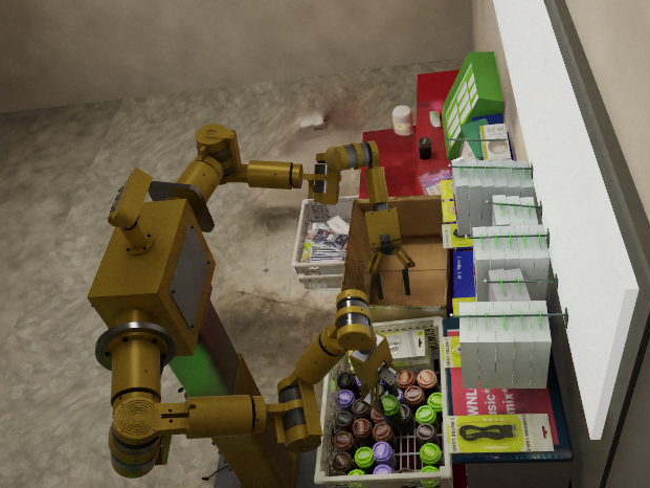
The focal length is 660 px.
Prompt: Which is closest to the camera between the white basket located at 446,475 and the green display carton located at 479,101?
Response: the white basket

Prompt: Depth-wise, how much farther is pixel 166,375 than pixel 349,458? In feet, please.
Response: 4.4 feet

Prompt: What's the straight distance from the white basket located at 446,475 over to the green-lidded canister located at 391,413? In feet, please.
Response: 0.6 feet

